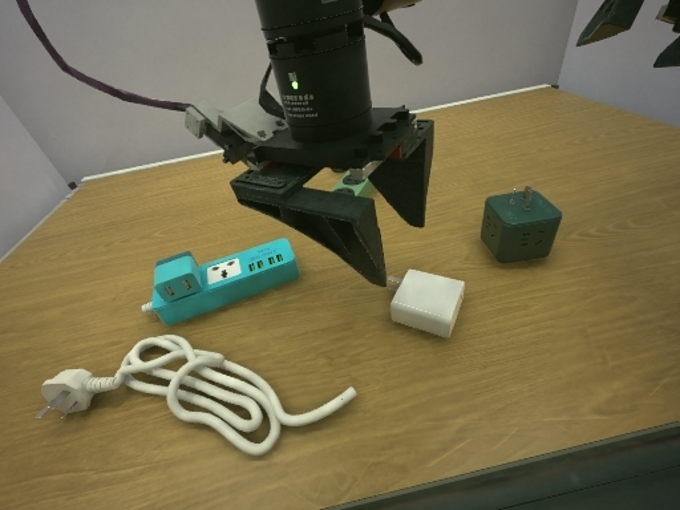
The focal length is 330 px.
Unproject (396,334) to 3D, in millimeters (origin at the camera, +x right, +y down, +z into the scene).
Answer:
(52, 73, 301)

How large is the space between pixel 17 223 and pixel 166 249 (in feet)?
1.314

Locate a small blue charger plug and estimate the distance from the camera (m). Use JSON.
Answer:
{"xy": [169, 271], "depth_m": 0.329}

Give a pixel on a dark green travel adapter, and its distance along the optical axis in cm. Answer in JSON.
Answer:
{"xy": [515, 230], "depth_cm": 31.5}

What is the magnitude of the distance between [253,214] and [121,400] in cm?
30.1

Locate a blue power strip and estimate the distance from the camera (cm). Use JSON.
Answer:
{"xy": [231, 278], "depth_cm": 35.1}

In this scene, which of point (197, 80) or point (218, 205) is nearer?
point (218, 205)

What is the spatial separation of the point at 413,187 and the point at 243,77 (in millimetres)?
602

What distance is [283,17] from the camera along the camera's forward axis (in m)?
0.162

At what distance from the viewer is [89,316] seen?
15.07 inches

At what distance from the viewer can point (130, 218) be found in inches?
22.25

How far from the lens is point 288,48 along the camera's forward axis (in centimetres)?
17.0

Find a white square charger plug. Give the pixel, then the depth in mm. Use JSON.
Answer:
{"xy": [420, 303], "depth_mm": 289}

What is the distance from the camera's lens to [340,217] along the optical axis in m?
0.181

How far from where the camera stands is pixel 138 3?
1.957 ft

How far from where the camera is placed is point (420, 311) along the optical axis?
0.284 m

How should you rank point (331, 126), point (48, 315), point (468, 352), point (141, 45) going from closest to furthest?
point (331, 126), point (468, 352), point (48, 315), point (141, 45)

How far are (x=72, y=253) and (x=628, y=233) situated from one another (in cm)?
74.6

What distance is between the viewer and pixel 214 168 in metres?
0.691

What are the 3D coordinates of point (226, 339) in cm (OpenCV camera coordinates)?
(-11.4, 8.4, 32.6)

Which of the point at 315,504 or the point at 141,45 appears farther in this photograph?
the point at 141,45
